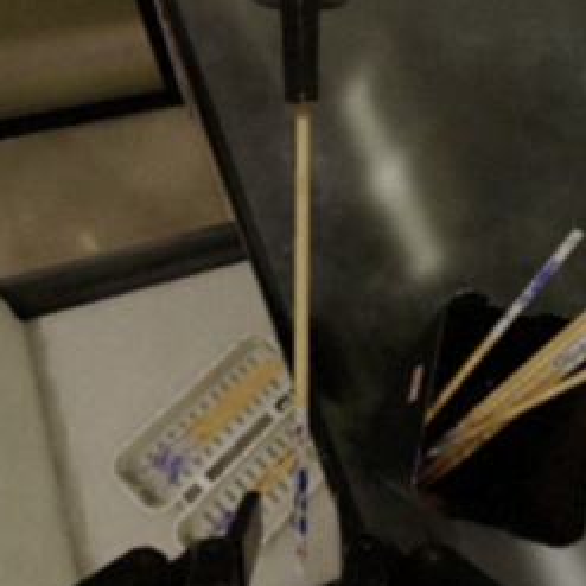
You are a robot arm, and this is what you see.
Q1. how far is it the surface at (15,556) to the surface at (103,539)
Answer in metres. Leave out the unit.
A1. 0.102

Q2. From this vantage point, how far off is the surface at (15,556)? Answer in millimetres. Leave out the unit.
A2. 347

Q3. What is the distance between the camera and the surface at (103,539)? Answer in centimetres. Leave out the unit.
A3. 42.6

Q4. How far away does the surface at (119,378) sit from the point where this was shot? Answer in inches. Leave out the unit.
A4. 20.6

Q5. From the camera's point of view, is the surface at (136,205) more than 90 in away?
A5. no

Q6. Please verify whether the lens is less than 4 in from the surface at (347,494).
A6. no

